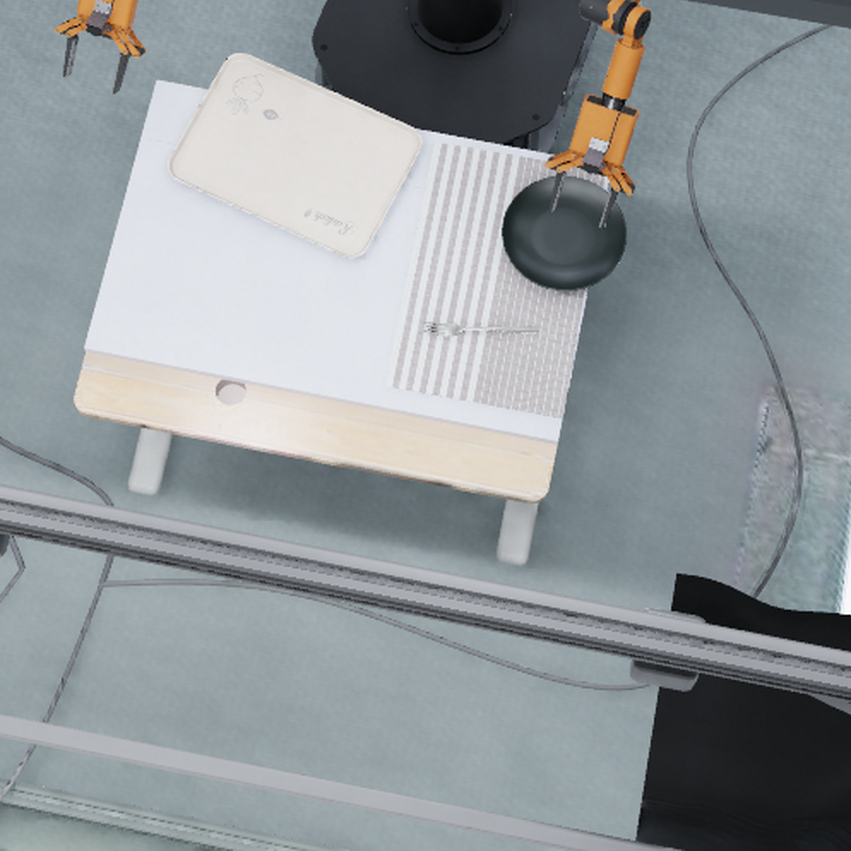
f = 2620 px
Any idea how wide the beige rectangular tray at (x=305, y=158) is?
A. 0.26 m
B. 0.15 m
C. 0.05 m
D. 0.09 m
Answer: A
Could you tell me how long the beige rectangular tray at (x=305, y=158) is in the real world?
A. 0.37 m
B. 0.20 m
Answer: A
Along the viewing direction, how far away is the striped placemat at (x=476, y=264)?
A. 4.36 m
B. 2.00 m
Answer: A
